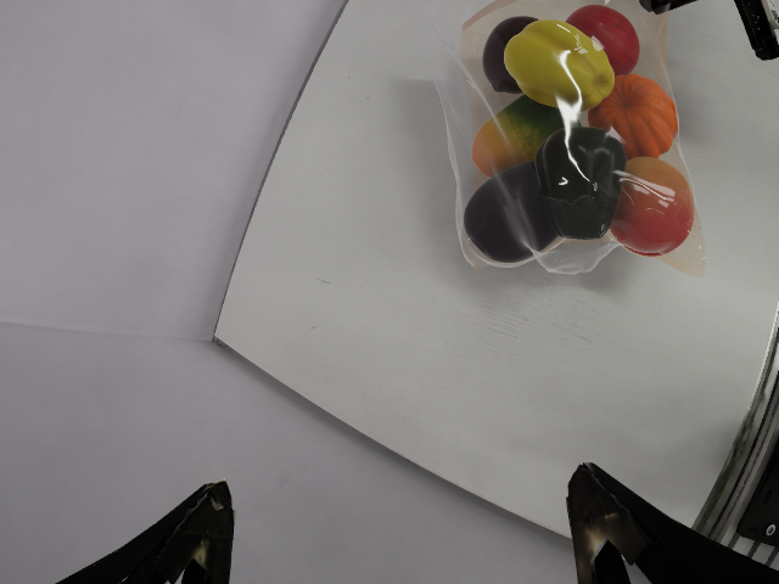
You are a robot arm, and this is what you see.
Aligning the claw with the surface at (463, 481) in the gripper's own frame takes 3.2 inches right and 10.4 inches down.
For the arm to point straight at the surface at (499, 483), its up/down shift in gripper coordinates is 10.0 inches down.
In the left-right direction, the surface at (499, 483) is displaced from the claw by 4.6 inches right.
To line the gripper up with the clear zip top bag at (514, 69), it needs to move 3.1 inches right.
